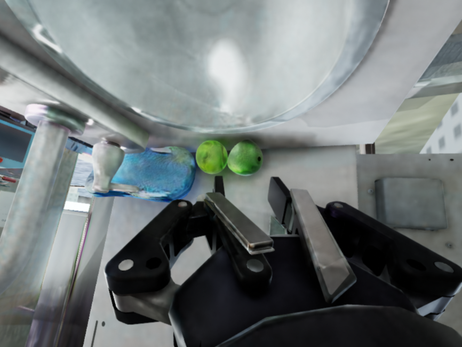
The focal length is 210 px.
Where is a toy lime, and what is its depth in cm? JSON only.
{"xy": [217, 160], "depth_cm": 19.5}
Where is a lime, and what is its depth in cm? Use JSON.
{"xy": [248, 162], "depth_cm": 18.5}
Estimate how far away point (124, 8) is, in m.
0.133
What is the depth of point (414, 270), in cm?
7.7
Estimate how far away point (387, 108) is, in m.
0.131
